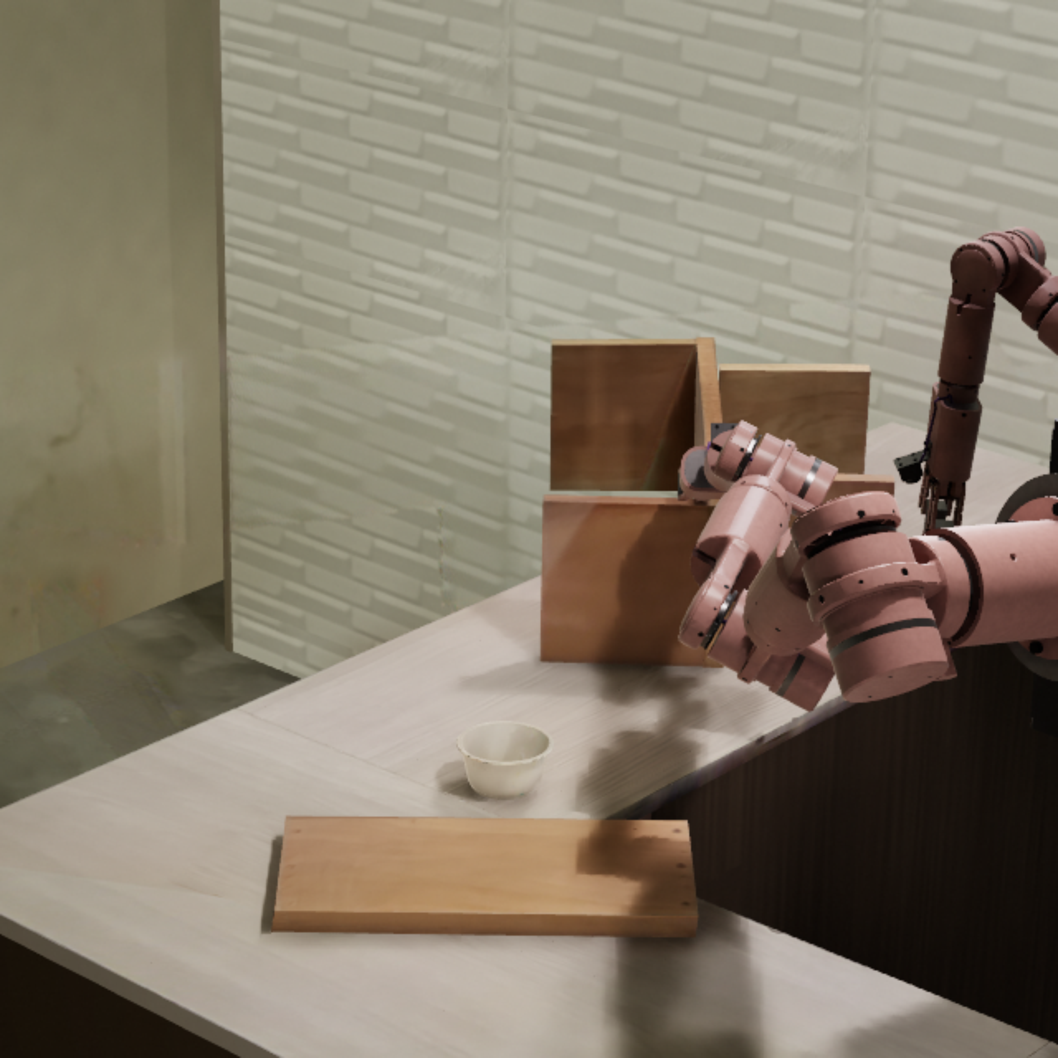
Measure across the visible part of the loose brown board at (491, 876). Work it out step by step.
Real span ~ 36.4 cm
Edge pixels: (279, 873), (694, 879)
Span in the image = sqrt((694 - 279)**2 + (879 - 873)**2) = 415 px
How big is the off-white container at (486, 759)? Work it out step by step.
Real span ~ 7.4 cm
Edge pixels: (464, 760), (545, 760)
Span in the image = 545 - 464 = 81 px
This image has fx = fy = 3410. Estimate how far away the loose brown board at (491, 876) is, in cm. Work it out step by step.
Distance from the camera = focal length * real span / span in the image = 3410 * 36.4 / 415 = 299.1 cm
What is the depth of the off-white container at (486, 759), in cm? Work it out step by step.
Distance from the camera = focal length * real span / span in the image = 3410 * 7.4 / 81 = 311.5 cm
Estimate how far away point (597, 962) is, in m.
2.891
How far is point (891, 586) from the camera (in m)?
2.554
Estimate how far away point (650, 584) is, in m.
3.423
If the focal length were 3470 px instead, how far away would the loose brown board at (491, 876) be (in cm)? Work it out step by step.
Distance from the camera = focal length * real span / span in the image = 3470 * 36.4 / 415 = 304.4 cm
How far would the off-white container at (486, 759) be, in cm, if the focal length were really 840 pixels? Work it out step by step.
Distance from the camera = focal length * real span / span in the image = 840 * 7.4 / 81 = 76.7 cm
